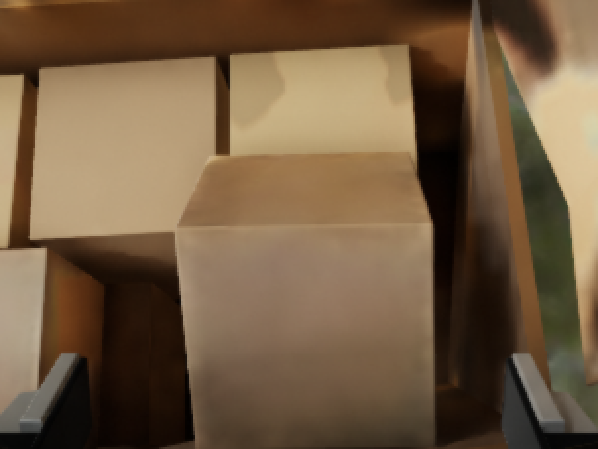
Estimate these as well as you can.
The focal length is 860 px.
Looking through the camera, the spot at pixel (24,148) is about 0.269 metres away.
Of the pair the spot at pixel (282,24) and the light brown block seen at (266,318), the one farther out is the spot at pixel (282,24).
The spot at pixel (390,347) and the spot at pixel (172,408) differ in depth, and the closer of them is the spot at pixel (390,347).
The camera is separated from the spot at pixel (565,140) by 0.209 metres.
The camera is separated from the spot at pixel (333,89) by 0.260 metres.
